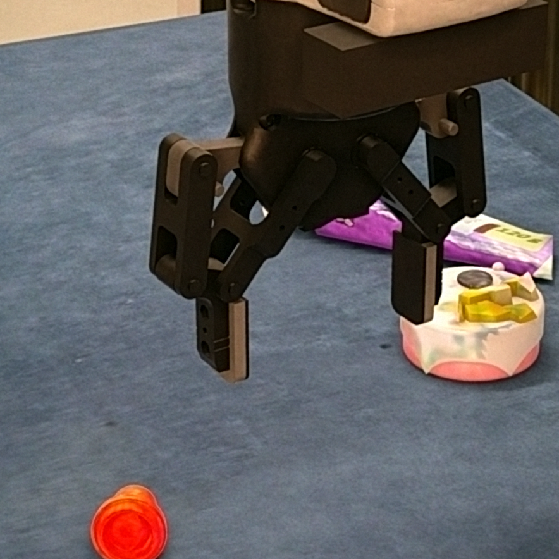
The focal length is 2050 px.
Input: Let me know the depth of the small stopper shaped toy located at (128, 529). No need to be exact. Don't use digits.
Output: thirty-four inches
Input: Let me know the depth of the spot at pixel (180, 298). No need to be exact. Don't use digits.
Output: forty-three inches
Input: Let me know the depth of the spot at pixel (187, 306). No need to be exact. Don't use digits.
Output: forty-two inches
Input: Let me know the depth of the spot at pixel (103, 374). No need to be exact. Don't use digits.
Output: forty inches
